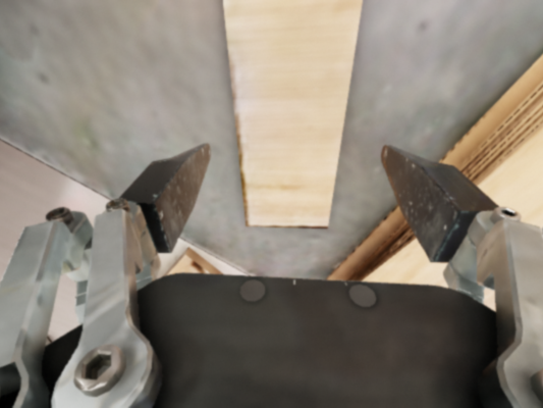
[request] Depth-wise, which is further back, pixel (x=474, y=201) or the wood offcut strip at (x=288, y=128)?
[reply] The wood offcut strip at (x=288, y=128)
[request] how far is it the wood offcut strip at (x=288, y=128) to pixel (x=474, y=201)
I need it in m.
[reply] 0.101 meters
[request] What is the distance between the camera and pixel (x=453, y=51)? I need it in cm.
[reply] 12.9 centimeters
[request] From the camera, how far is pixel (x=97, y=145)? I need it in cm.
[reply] 16.7 centimeters
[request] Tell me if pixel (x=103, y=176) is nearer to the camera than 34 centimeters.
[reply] Yep
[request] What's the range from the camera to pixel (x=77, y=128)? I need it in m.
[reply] 0.161 meters
